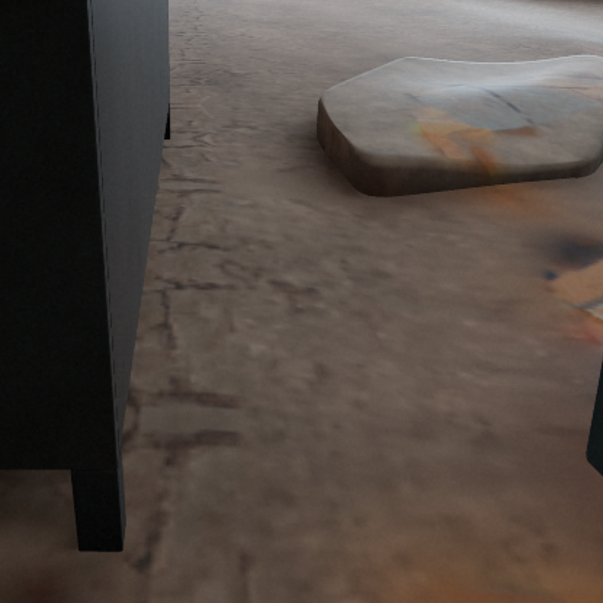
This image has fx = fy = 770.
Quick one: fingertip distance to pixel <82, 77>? 444 millimetres
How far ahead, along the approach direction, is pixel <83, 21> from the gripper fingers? 433 millimetres
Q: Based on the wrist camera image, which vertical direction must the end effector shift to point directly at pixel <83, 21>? Up
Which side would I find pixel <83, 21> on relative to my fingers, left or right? Left
